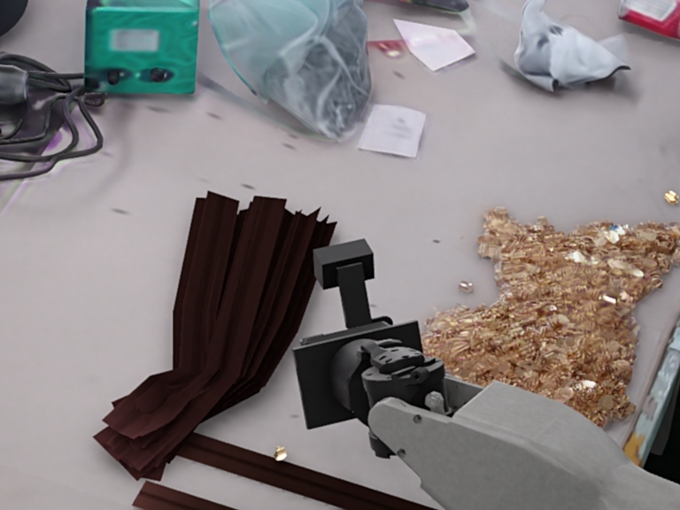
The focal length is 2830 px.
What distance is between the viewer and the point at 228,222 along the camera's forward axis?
97.70 inches

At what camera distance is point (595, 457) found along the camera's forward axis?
2033 millimetres

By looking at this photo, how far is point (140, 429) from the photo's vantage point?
7.480 ft

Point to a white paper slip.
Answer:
(441, 46)

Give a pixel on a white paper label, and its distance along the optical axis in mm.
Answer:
[387, 138], 2605 mm

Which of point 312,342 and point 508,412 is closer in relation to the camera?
point 508,412

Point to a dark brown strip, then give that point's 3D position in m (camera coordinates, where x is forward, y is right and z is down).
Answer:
(343, 496), at (2.279, 0.002, 0.194)

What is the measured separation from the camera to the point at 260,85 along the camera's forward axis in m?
2.61

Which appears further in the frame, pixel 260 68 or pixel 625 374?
pixel 260 68

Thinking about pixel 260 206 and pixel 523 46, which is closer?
pixel 260 206

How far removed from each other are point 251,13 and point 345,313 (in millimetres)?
482

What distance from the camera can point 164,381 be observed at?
2.32 metres

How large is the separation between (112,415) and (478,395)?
0.36 metres

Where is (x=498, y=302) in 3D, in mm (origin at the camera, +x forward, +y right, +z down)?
(2443, 137, 41)

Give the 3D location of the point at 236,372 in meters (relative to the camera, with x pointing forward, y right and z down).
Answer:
(2.339, -0.085, 0.097)

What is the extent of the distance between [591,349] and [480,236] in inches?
6.36

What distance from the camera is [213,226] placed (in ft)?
8.11

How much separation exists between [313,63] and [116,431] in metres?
0.47

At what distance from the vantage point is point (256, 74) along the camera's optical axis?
260.7 centimetres

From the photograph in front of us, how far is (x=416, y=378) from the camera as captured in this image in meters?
2.06
